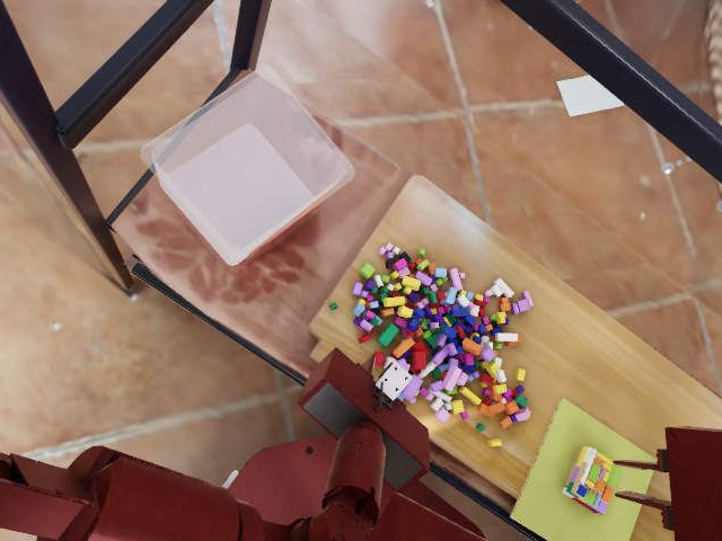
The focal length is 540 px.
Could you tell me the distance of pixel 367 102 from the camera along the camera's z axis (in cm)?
137.6

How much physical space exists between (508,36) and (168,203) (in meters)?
1.207

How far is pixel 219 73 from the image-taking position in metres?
1.273

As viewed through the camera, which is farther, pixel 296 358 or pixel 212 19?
pixel 212 19

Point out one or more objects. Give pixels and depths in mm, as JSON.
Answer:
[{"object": "translucent plastic storage box", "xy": [229, 174], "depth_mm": 757}]

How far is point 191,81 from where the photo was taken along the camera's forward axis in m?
1.249

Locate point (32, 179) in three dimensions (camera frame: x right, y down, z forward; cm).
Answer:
(-68.5, -18.9, 111.0)

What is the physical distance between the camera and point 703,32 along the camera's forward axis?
1783 millimetres

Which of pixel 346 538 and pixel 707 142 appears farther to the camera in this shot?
pixel 707 142

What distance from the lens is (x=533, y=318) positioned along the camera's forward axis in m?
0.840

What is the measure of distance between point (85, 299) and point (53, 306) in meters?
0.060

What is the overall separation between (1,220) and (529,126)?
1303 millimetres

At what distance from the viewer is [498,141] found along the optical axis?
1471 mm

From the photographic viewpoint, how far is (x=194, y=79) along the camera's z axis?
1253mm

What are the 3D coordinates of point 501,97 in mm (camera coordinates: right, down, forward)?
(385, -475, 1501)

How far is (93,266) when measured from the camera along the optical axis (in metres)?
1.115

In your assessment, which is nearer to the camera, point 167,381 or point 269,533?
point 269,533

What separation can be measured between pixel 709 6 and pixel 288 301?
1.871 meters
